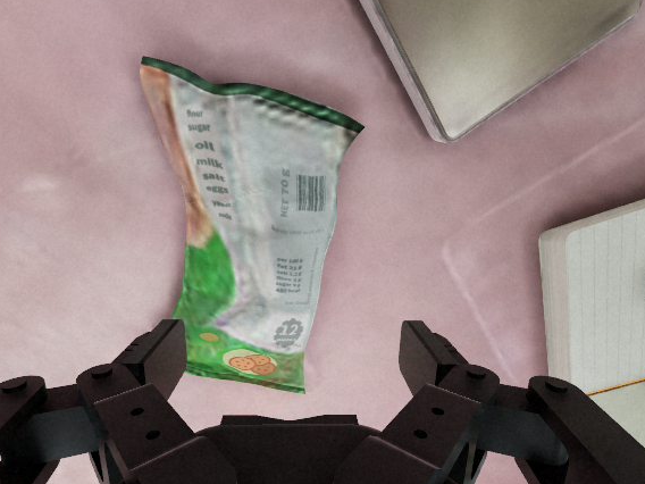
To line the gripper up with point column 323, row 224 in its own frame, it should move 1.6 cm to the right and 3.8 cm up.
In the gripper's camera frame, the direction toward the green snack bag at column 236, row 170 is up.
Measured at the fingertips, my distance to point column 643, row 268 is 22.9 cm.
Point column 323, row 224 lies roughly 7.6 cm from the fingertips.
